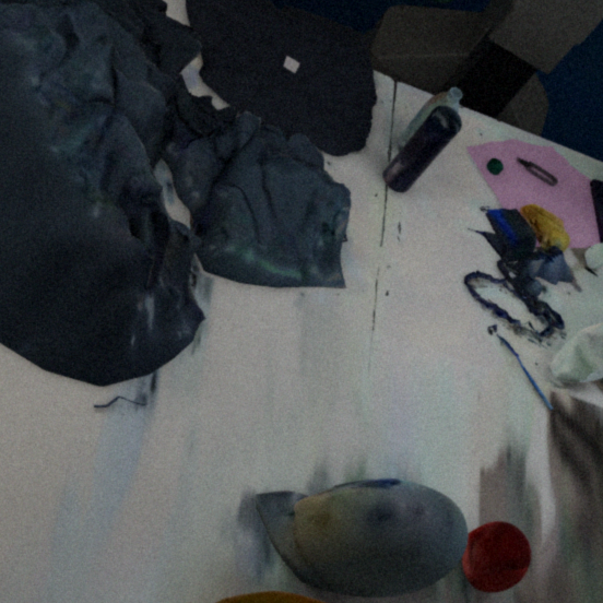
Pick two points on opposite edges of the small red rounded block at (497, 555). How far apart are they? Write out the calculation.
Physical size ~ 12.8 cm
Opposite edges: (487, 592), (507, 522)
Apparent size = sqrt((507 - 487)**2 + (592 - 522)**2) = 73 px
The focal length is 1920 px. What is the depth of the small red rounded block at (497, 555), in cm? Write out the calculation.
Depth = focal length * physical size / apparent size = 1920 * 12.8 / 73 = 336.7 cm
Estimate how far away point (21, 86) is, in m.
3.223
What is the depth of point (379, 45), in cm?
468.3
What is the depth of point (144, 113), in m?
3.384
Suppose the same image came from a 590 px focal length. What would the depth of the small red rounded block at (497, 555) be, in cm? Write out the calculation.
Depth = focal length * physical size / apparent size = 590 * 12.8 / 73 = 103.5 cm
